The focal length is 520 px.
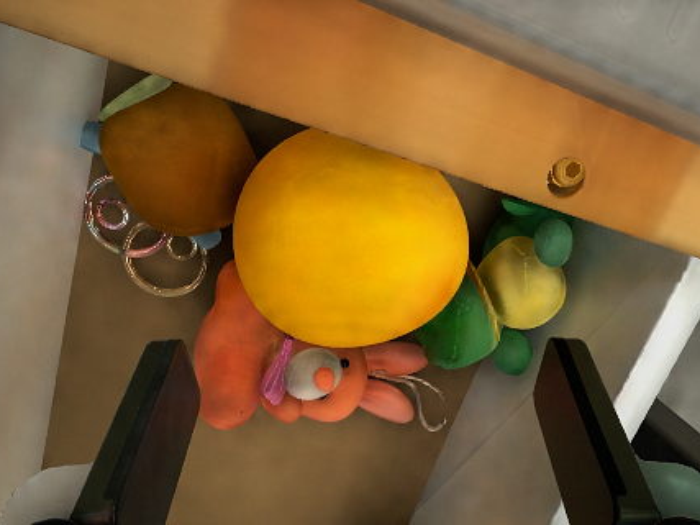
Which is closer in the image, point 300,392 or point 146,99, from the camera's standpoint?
point 146,99

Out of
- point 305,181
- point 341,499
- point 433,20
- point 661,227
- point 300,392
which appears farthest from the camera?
point 341,499

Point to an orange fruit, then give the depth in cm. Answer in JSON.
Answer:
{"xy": [395, 238], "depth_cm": 12.0}

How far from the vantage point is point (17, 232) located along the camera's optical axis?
0.13 m

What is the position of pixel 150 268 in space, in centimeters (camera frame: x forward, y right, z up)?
(19.0, -7.1, -0.2)

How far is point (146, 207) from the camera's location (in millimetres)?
151

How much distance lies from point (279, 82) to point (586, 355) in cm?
7.5

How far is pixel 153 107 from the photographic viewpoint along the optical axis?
0.455ft

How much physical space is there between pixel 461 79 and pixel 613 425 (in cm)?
6.4

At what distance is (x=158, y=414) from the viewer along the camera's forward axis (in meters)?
0.10

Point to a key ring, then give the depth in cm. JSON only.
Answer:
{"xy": [131, 273], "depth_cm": 18.6}

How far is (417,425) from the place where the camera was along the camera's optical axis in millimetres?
212

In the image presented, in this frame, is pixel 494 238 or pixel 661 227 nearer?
pixel 661 227

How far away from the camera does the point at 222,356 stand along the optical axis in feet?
0.55

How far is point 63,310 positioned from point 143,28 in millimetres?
140

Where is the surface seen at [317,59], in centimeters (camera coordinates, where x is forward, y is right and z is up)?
(8.4, -0.5, 3.2)

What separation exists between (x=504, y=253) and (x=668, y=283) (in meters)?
0.05

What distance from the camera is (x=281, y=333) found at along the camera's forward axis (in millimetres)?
183

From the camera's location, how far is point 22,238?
0.13 m
